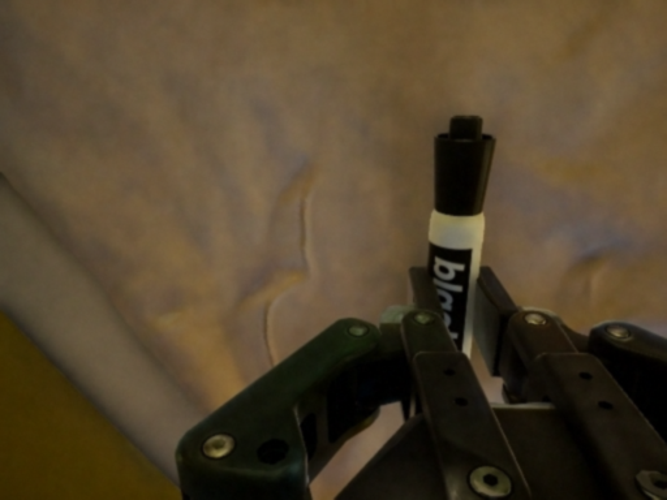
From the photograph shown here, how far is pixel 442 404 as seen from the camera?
0.086m

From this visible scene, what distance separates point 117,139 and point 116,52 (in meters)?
0.032

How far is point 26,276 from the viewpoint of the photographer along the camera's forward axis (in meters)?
0.209

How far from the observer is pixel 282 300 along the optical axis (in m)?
0.196

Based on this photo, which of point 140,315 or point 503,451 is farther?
point 140,315

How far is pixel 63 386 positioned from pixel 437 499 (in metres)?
0.209

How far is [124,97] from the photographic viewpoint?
0.567ft

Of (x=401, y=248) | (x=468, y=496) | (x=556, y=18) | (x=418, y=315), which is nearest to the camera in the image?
(x=468, y=496)

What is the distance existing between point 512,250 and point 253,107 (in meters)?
0.115

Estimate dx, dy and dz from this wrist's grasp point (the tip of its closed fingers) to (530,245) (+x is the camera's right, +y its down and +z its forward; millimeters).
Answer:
(37, -17, 14)

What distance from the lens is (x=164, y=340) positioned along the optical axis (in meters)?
0.200

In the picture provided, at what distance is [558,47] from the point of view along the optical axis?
0.155 m

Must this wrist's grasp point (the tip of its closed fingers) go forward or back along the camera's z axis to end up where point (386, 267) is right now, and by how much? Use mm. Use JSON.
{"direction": "forward", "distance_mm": 21}

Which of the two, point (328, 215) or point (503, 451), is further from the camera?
point (328, 215)

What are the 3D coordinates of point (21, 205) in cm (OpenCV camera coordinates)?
(-13.3, -1.9, 19.7)

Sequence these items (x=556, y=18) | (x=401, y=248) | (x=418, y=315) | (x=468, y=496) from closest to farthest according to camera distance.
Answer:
(x=468, y=496), (x=418, y=315), (x=556, y=18), (x=401, y=248)

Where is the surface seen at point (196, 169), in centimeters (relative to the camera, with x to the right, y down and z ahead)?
(-5.4, -3.2, 18.2)

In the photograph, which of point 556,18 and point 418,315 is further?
point 556,18

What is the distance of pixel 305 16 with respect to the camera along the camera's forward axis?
158 mm

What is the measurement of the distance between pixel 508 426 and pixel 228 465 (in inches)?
2.07

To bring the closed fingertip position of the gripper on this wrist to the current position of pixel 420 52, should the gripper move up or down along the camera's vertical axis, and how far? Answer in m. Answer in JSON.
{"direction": "up", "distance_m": 0.083}

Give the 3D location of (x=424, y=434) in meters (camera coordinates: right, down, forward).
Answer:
(0.017, 0.035, 0.087)

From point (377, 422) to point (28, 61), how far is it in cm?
19.6

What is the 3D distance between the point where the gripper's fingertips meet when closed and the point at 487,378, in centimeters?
5.2

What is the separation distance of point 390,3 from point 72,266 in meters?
0.170

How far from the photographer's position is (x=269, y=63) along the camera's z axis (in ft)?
0.539

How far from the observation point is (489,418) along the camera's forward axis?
3.21 inches
